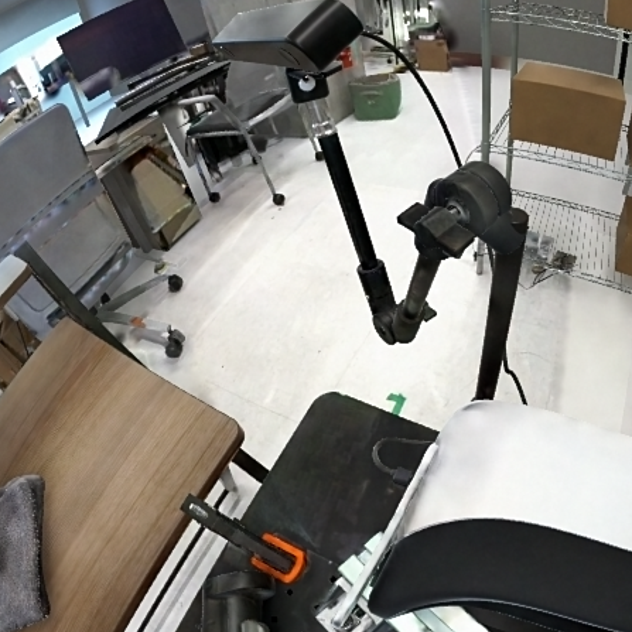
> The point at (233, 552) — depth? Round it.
The point at (233, 552) sits about 30 cm away.
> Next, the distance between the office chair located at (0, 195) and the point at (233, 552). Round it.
It comes to 114 cm.
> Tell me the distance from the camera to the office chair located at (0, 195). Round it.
89 cm from the camera.
